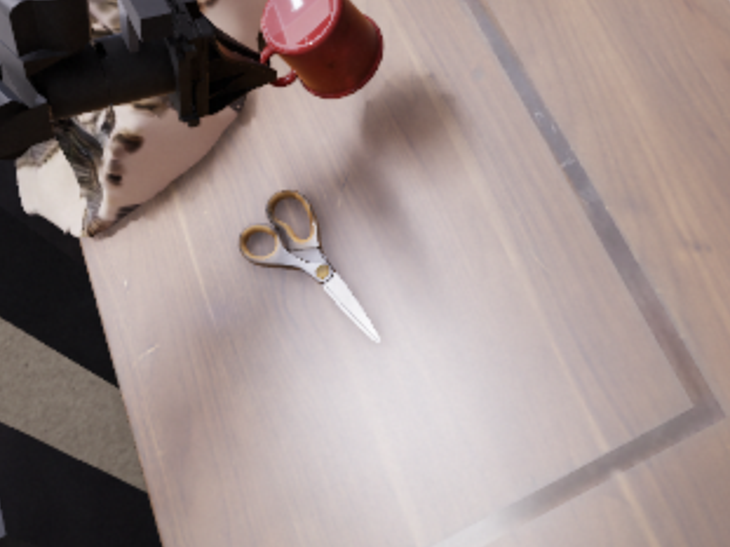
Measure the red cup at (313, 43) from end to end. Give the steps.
Real span ≈ 11.0 cm
Endpoints: (270, 0), (358, 88)
Span in pixels = √((358 - 270)² + (88 - 0)²) = 124 px
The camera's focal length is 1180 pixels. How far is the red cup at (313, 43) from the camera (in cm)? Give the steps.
Distance = focal length × real span / span in pixels = 1180 × 11.0 / 124 = 104.7 cm
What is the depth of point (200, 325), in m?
1.125
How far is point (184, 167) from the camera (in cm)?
119.4
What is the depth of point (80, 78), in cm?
94.5
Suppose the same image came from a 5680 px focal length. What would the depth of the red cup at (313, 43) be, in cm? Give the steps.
Distance = focal length × real span / span in pixels = 5680 × 11.0 / 124 = 503.9 cm
